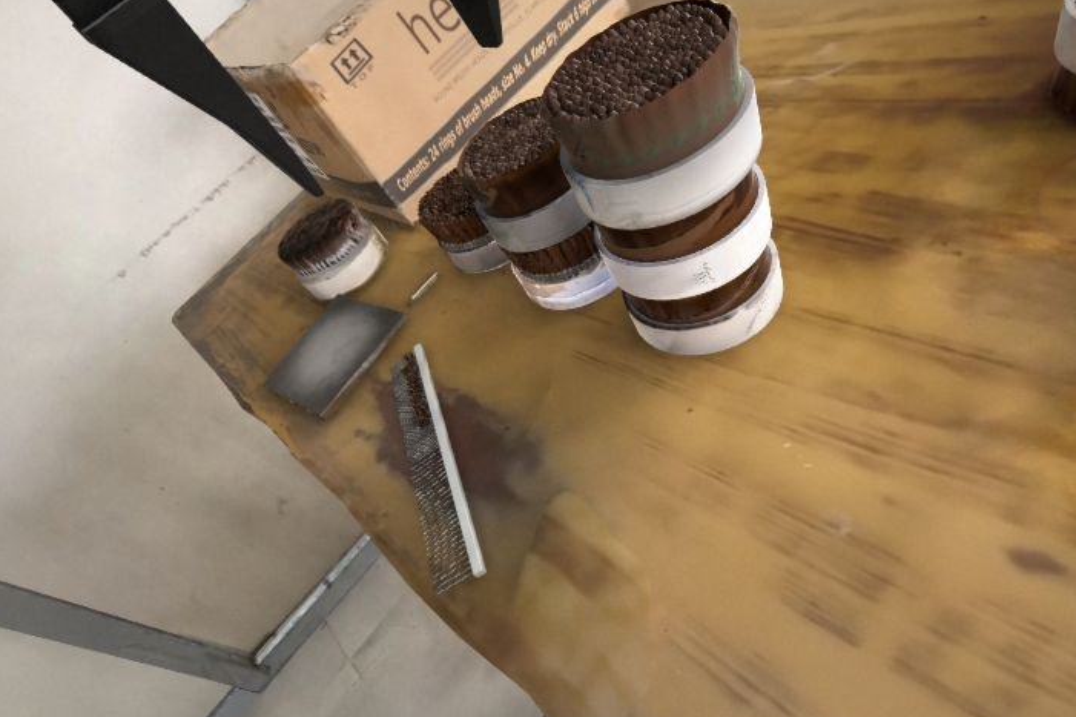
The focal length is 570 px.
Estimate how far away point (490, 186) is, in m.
0.315
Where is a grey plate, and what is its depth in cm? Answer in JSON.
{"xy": [315, 390], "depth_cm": 43.6}
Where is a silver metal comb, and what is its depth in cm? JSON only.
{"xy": [419, 421], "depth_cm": 36.4}
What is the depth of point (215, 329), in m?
0.593
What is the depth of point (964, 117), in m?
0.327
